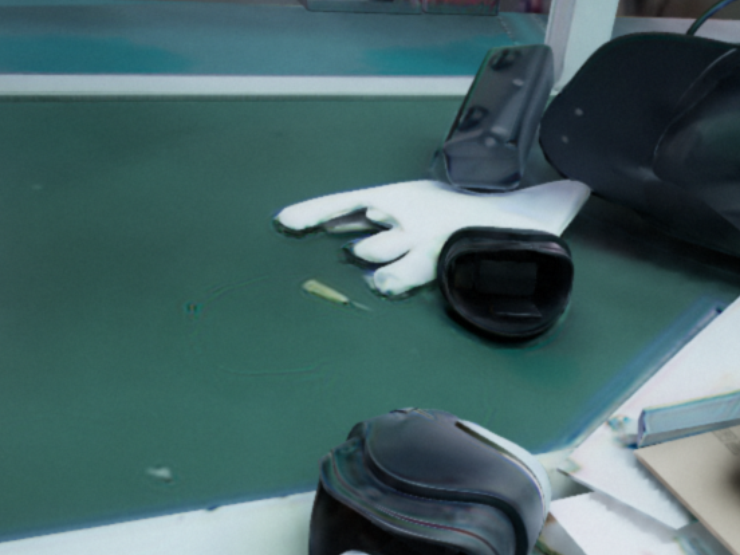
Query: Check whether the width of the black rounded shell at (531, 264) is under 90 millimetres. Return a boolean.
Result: True
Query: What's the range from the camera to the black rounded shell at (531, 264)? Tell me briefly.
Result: Close to 302 millimetres.
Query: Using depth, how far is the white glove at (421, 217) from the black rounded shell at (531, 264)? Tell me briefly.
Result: Roughly 81 millimetres in a straight line.
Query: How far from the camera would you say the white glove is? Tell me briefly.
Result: Looks like 362 millimetres.
